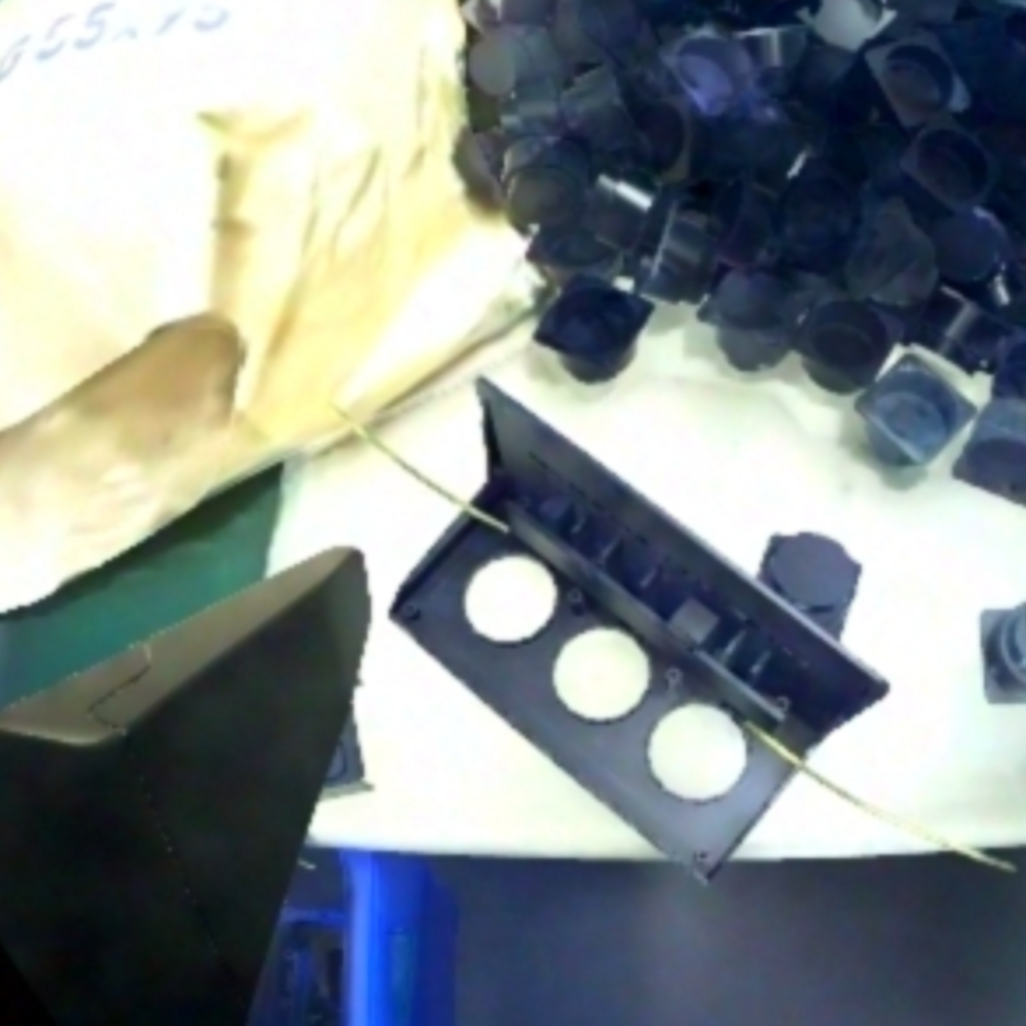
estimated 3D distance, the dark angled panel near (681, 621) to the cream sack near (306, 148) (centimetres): 22.9
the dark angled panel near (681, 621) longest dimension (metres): 0.180
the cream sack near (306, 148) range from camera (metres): 0.299
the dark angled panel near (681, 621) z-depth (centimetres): 33.5
